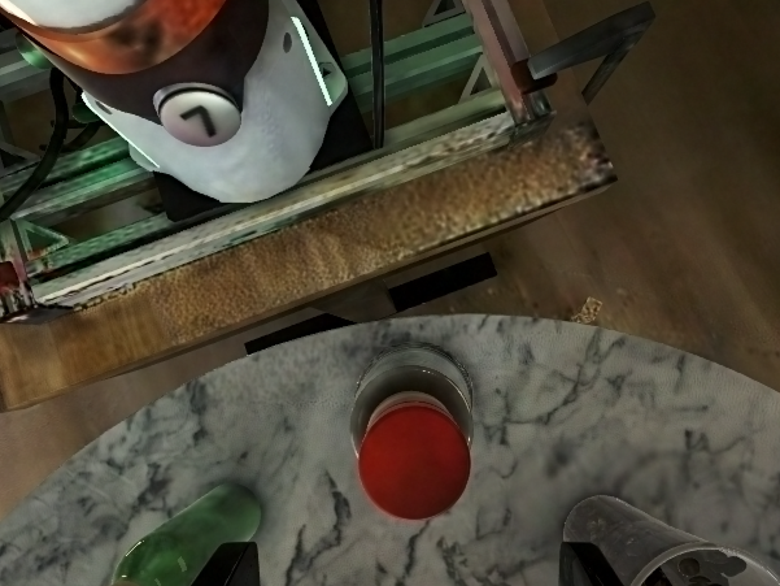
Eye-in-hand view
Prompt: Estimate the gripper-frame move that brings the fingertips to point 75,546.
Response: Shift 26.9 cm left, 15.9 cm down and 21.4 cm forward.

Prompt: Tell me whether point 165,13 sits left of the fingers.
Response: yes

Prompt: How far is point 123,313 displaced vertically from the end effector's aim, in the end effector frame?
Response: Looks like 2.0 cm up.

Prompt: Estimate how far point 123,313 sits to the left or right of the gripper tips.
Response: That's 26.3 cm left.

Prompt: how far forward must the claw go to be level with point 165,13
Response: Around 9.9 cm forward.

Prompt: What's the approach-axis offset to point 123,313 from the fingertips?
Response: That'd be 28.0 cm.

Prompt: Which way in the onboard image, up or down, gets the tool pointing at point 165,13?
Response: That's a move up.

